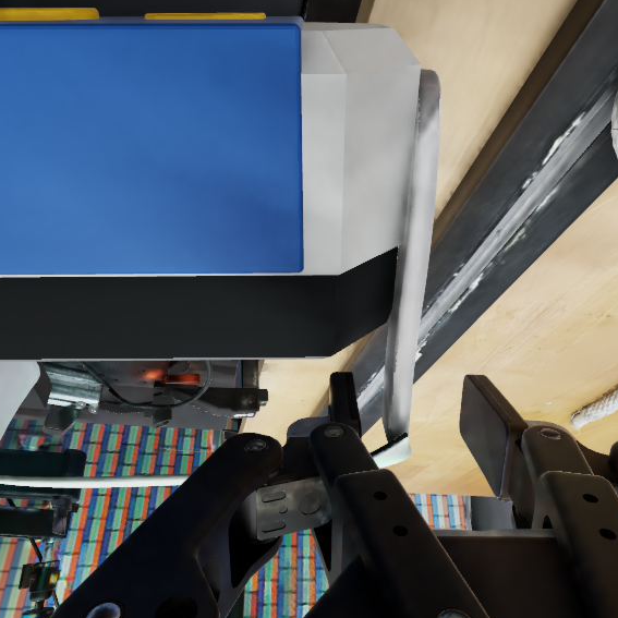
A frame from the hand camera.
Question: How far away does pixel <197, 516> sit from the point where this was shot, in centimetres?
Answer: 9.0 cm.

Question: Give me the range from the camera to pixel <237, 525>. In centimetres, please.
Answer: 11.4 cm.

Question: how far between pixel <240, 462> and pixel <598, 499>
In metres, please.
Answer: 0.069 m.

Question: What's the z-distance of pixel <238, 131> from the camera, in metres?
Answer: 0.128 m.

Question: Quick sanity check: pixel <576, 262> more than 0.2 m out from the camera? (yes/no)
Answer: Yes.

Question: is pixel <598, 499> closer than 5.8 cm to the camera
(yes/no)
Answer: No.

